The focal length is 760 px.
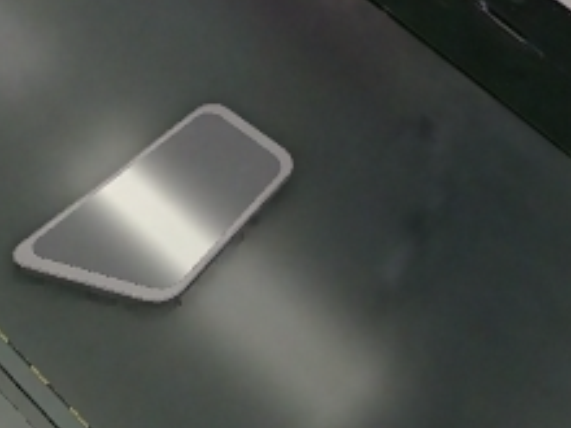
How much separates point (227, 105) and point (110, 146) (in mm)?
87

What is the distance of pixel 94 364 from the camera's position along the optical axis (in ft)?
1.391

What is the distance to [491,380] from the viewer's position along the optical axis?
46.6 centimetres

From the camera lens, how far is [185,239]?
0.457 m

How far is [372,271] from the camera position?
1.593 ft

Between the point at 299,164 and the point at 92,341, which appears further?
the point at 299,164

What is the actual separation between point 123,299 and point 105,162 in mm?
97

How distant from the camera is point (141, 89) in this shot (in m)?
0.517

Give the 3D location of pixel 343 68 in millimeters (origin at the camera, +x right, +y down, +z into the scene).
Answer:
(44, -109, 562)

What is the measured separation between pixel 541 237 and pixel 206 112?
0.802ft

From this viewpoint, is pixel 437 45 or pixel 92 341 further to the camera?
pixel 437 45

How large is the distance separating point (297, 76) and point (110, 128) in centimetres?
14.2

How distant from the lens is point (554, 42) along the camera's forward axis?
24.33 inches

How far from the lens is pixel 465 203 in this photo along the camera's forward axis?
525 mm

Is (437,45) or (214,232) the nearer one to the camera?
(214,232)

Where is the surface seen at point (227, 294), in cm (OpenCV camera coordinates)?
(-3.5, 4.8, 45.9)

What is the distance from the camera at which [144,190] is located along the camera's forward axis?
0.467 meters

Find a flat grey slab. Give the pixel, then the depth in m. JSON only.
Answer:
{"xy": [219, 175], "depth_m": 0.483}
